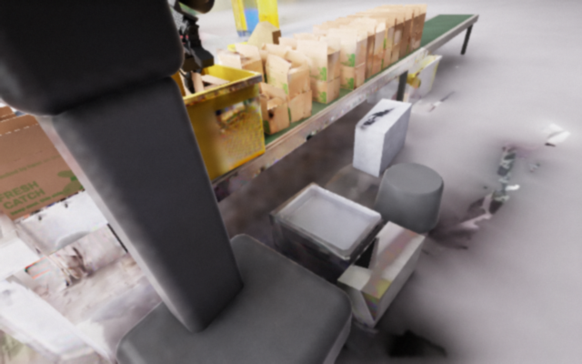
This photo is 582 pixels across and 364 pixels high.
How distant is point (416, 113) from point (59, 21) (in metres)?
2.252

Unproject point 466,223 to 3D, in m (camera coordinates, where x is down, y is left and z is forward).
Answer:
(0.185, -0.787, 1.205)

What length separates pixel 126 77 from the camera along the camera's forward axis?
356mm

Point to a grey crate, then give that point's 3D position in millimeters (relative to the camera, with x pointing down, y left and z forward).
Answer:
(348,227), at (164, -210, 979)

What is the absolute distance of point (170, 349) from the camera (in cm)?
64.1

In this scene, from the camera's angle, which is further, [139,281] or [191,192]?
[139,281]

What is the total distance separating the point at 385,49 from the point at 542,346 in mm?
1644

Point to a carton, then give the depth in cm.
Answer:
[287, 75], 113.4 cm

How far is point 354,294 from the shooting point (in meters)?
0.826

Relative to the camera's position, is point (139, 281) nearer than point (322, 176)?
Yes

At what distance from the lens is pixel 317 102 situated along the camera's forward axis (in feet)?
4.716

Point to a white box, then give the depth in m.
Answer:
[376, 133], 1.385 m

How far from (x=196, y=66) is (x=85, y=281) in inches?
39.05

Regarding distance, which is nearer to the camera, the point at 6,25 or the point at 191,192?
the point at 6,25

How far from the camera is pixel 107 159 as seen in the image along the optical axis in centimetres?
37.3

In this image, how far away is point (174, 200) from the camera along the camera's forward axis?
0.480m

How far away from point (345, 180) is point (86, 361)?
1280mm

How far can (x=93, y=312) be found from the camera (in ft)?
3.317

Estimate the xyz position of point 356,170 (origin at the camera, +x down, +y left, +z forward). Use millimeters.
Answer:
(-67, -389, 1589)

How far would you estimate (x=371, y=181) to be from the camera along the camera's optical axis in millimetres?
1497
